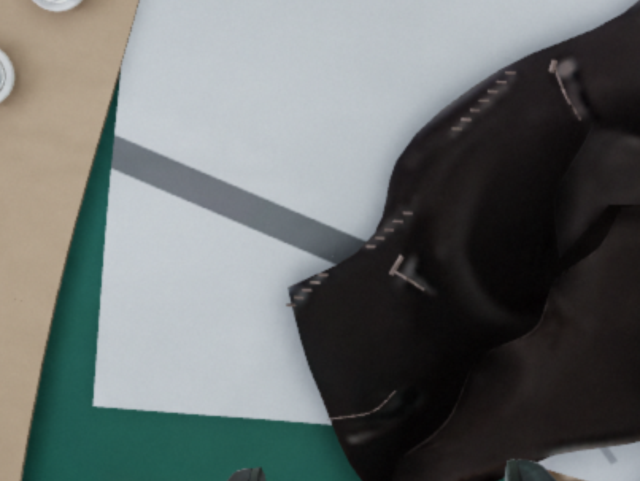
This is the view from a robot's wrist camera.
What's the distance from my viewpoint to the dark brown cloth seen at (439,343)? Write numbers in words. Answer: Two hundred eighty-three millimetres.
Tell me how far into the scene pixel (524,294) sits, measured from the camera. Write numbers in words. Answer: Two hundred eighty-one millimetres.
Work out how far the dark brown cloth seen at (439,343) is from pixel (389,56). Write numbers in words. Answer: One hundred one millimetres.
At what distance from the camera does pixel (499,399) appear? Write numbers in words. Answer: Two hundred eighty-five millimetres.
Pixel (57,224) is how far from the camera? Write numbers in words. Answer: Two hundred ninety-three millimetres.
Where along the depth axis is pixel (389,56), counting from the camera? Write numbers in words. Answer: Two hundred eighty millimetres.
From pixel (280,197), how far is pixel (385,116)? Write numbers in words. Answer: Forty-seven millimetres.
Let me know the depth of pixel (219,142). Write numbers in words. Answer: Two hundred eighty-eight millimetres.
